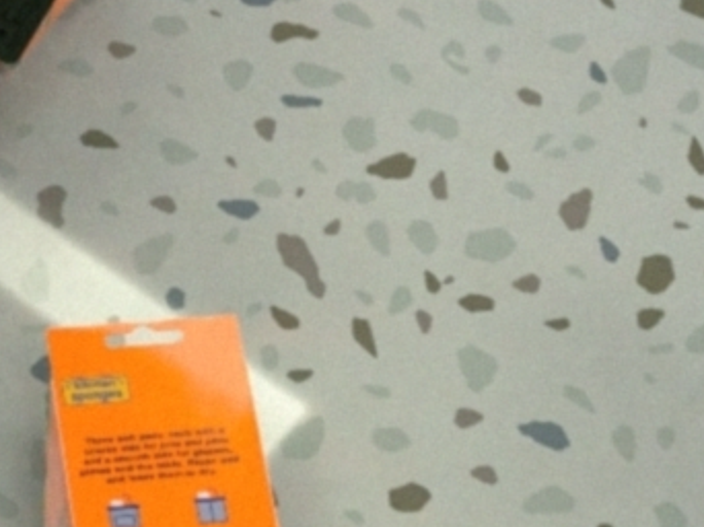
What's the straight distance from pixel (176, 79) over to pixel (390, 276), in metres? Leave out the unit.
0.12
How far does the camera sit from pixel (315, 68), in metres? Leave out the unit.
1.25
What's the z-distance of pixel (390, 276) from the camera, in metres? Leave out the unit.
1.21
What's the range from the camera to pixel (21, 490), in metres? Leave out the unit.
1.13
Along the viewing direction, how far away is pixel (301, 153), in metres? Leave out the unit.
1.23
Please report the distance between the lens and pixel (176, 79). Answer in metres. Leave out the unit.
1.24
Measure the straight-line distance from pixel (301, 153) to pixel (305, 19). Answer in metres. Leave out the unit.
0.07
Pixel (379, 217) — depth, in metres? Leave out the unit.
1.22
